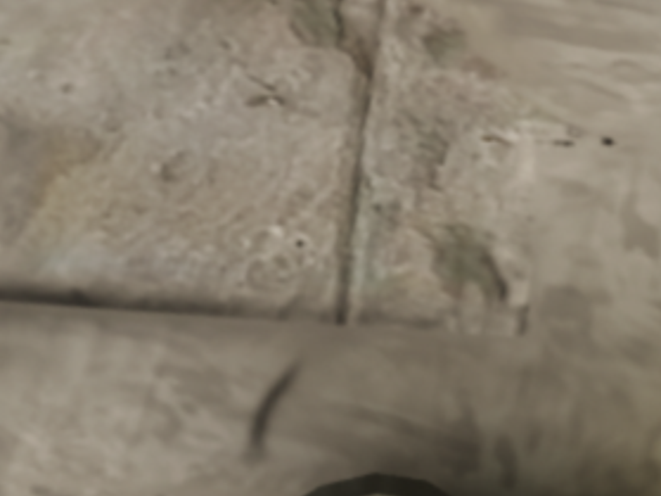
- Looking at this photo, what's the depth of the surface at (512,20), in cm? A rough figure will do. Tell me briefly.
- Estimated at 20 centimeters.
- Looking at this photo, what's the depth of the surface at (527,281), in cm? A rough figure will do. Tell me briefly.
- Estimated at 19 centimeters.
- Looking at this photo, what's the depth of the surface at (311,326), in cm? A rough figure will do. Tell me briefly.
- Estimated at 20 centimeters.
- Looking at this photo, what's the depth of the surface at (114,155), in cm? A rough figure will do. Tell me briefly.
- Estimated at 21 centimeters.
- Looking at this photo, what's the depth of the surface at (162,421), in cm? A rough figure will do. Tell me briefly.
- Estimated at 21 centimeters.
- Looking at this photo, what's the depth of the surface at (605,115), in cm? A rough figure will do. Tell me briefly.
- Estimated at 19 centimeters.
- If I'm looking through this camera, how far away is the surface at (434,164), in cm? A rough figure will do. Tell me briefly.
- Close to 20 centimeters.
